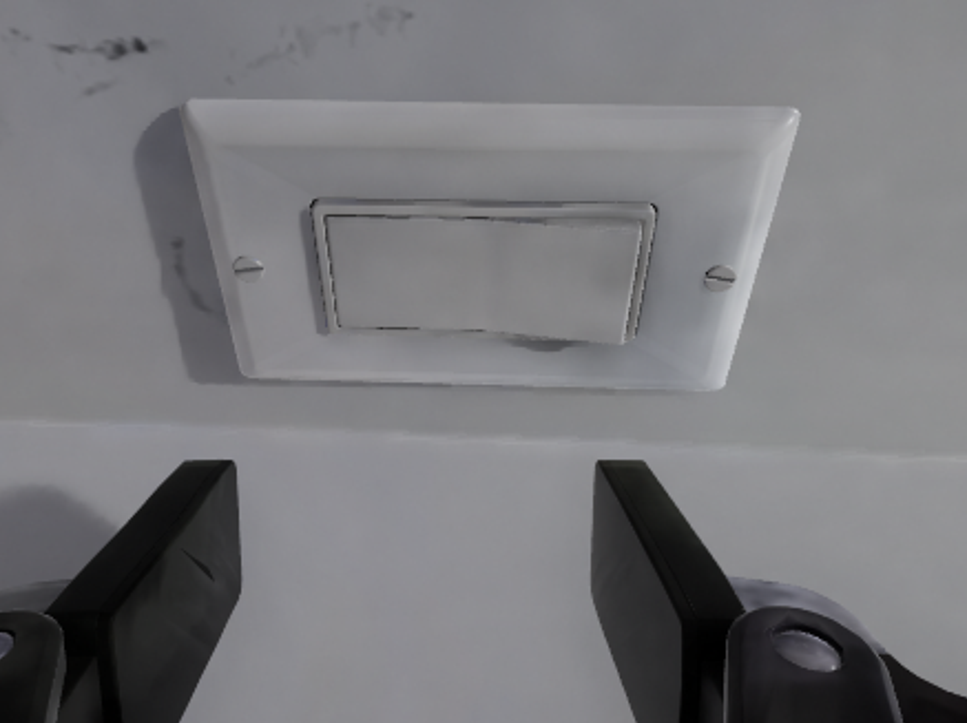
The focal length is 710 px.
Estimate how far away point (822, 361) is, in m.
0.165
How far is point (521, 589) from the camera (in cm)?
15.3
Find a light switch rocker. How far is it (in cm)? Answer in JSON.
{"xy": [560, 288], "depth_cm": 14.6}
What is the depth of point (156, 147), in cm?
14.4
